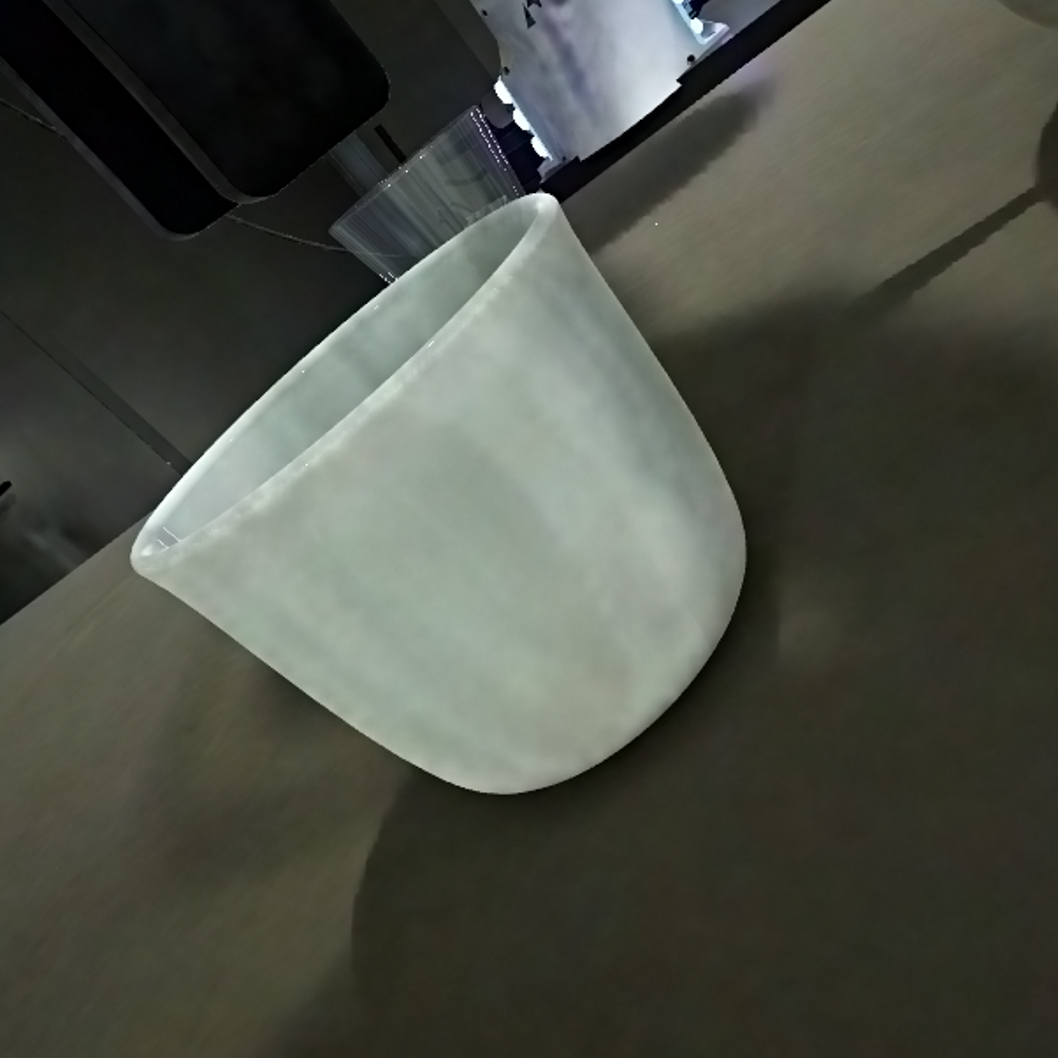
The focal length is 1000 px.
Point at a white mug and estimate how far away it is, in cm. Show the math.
Location: (591, 566)
Opposite edges: (305, 693), (665, 373)
Size in the image = sqrt((665 - 305)^2 + (693 - 373)^2) = 482 px
Physical size: about 7.6 cm
Distance = focal length * physical size / size in the image = 1000 * 7.6 / 482 = 15.8 cm
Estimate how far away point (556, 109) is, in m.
0.765
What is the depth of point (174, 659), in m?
0.408
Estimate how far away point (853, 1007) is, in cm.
11.1
